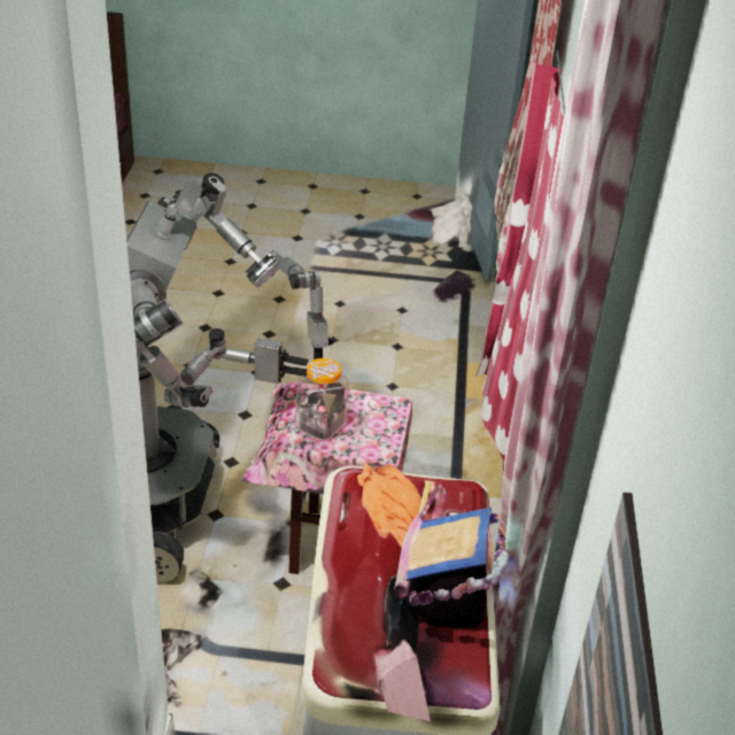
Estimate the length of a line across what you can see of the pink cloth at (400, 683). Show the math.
Actual span ≈ 10.2 cm
Endpoints: (377, 688), (421, 679)
Span in pixels = sqrt((421 - 377)^2 + (688 - 679)^2) = 45 px
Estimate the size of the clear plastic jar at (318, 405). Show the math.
Actual span ≈ 17.4 cm
Endpoints: (295, 404), (346, 408)
Span in pixels = sqrt((346 - 295)^2 + (408 - 404)^2) = 51 px
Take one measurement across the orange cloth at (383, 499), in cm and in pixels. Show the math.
Actual span ≈ 16.4 cm
Endpoints: (361, 504), (417, 494)
Span in pixels = sqrt((417 - 361)^2 + (504 - 494)^2) = 57 px
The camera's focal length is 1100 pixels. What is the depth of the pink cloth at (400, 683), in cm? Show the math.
Distance = focal length * actual span / span in pixels = 1100 * 10.2 / 45 = 249.3 cm
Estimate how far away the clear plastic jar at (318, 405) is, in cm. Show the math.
Distance = focal length * actual span / span in pixels = 1100 * 17.4 / 51 = 375.3 cm
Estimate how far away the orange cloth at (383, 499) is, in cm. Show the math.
Distance = focal length * actual span / span in pixels = 1100 * 16.4 / 57 = 316.5 cm
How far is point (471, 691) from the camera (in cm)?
251.4
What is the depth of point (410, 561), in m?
2.722
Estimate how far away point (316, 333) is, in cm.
355.6
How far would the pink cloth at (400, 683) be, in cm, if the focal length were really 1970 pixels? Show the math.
Distance = focal length * actual span / span in pixels = 1970 * 10.2 / 45 = 446.5 cm
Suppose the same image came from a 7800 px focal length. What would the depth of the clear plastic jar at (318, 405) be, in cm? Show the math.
Distance = focal length * actual span / span in pixels = 7800 * 17.4 / 51 = 2661.2 cm
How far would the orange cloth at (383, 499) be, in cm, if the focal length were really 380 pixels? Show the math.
Distance = focal length * actual span / span in pixels = 380 * 16.4 / 57 = 109.3 cm
